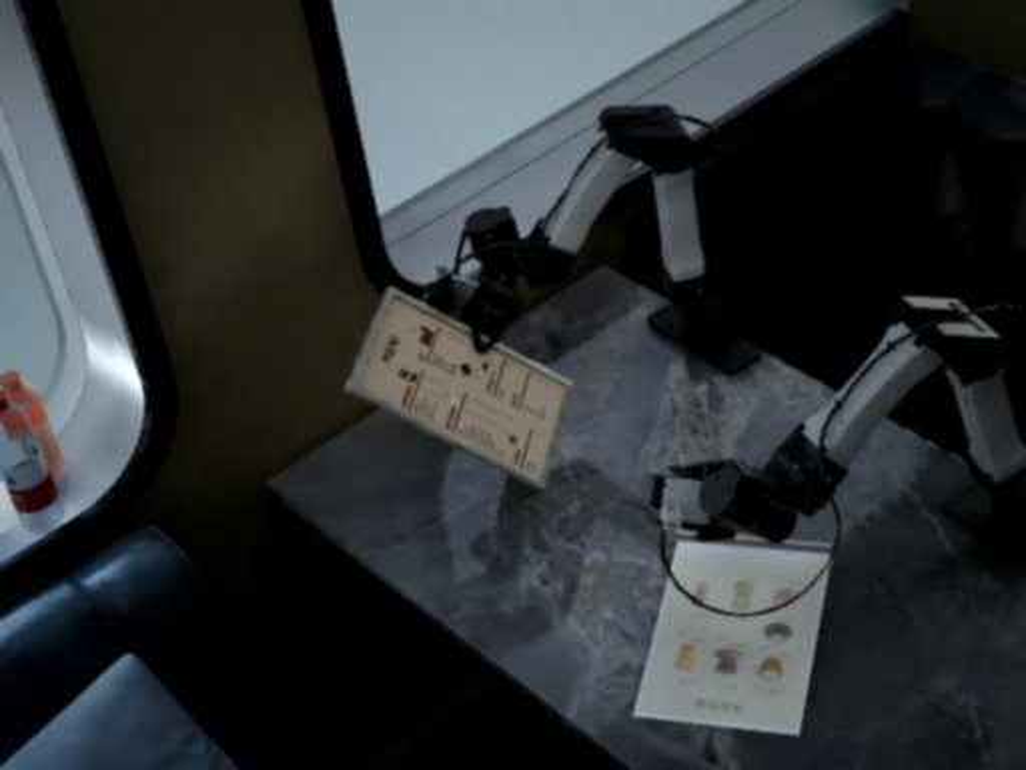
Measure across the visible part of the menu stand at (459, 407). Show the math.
Actual size ≈ 30.3 cm
Edges: (358, 354), (553, 457)
Apparent size = sqrt((553 - 358)^2 + (457 - 354)^2) = 221 px
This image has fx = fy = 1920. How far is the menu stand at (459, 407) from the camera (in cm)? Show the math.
Distance = focal length * actual size / apparent size = 1920 * 30.3 / 221 = 263.2 cm
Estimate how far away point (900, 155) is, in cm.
335.7
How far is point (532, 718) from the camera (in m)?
3.386
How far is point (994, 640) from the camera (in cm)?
245.5
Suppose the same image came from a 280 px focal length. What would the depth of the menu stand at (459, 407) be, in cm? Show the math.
Distance = focal length * actual size / apparent size = 280 * 30.3 / 221 = 38.4 cm
